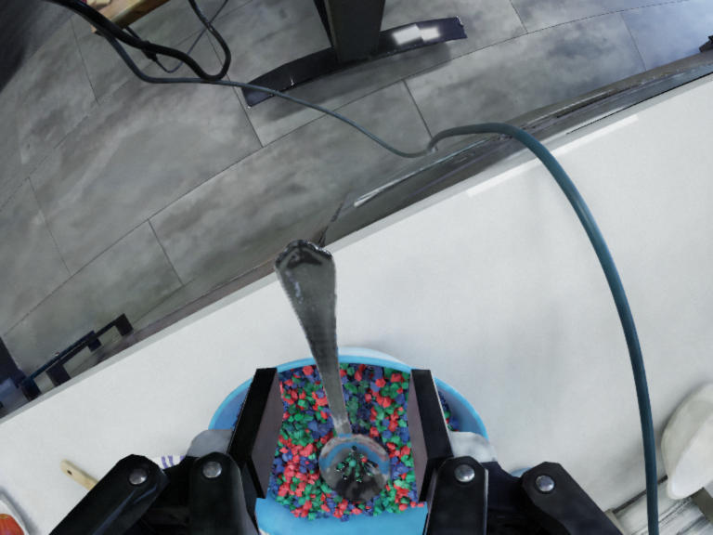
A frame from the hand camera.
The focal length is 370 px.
the metal spoon at x=311, y=285 further from lens than pixel x=356, y=87
(yes/no)
no
Estimate the distance from the camera to pixel x=63, y=420.
27.6 cm
What's the depth of pixel x=251, y=94 in this frame?
86.4 cm
